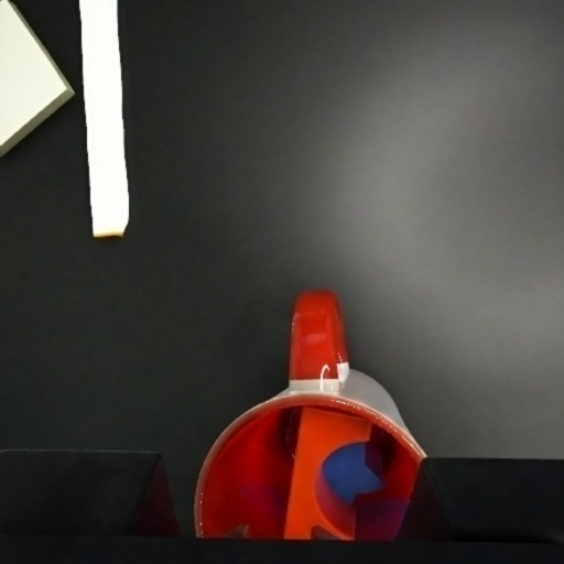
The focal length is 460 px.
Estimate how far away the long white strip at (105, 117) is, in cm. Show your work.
Physical span ≈ 2.3 cm
Opposite edges: (86, 119), (122, 117)
Span in the image = √((122 - 86)² + (119 - 117)²) = 36 px
Depth = focal length × physical span / span in the image = 460 × 2.3 / 36 = 29.4 cm
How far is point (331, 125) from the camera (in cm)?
27.0
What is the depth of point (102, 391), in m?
0.296
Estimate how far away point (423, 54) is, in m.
0.261
